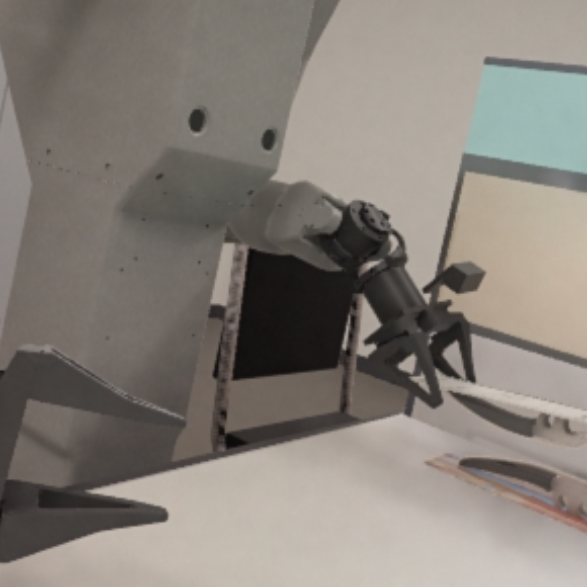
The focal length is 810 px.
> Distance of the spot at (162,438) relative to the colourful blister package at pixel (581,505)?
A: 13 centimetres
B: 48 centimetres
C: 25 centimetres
B
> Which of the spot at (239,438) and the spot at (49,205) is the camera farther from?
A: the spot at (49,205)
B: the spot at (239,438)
B
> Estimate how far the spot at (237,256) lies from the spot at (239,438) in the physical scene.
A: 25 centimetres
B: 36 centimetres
B
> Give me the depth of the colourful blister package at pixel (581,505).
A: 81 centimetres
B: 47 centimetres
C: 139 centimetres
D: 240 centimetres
A
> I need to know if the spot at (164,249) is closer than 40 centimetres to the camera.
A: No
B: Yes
A
